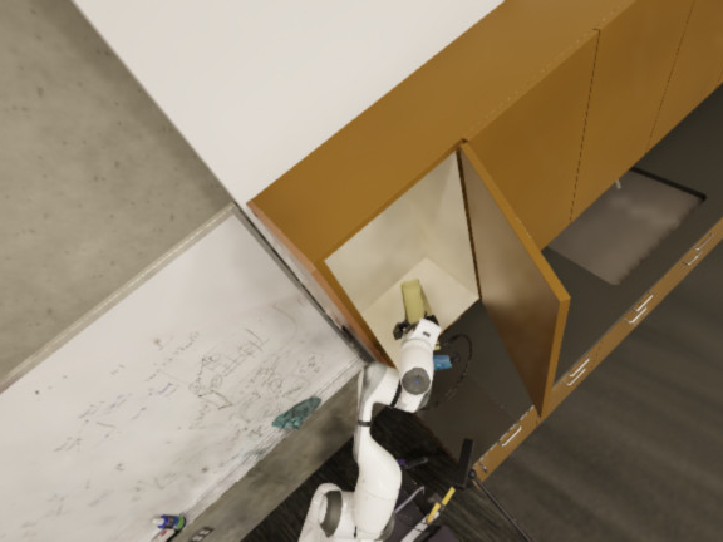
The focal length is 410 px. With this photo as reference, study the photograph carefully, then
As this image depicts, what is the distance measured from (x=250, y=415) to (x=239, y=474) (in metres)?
0.388

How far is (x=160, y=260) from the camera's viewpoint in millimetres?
1179

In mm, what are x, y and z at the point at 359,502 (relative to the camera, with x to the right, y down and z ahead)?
(-5, 589, 1028)

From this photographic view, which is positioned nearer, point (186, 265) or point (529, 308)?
point (529, 308)

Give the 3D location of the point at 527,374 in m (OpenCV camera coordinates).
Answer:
(0.494, 0.309, 1.209)

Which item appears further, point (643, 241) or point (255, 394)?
point (643, 241)

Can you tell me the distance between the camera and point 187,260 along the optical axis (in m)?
1.228

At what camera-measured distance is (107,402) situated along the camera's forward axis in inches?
52.87

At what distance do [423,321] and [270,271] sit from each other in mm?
630

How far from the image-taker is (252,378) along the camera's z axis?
5.700 ft

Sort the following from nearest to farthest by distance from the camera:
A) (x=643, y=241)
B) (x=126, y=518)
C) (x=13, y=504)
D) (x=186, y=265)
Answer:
(x=186, y=265), (x=13, y=504), (x=126, y=518), (x=643, y=241)

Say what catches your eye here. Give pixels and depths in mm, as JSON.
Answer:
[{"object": "teal cloth", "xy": [288, 419], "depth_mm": 2018}, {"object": "wall cupboard door", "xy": [508, 280], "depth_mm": 980}]

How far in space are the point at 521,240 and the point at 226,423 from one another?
1.565 meters

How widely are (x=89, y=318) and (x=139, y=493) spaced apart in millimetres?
1011

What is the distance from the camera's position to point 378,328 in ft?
5.289

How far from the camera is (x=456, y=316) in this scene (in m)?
1.536

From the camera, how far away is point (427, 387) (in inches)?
38.59

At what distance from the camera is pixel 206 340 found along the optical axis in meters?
1.456
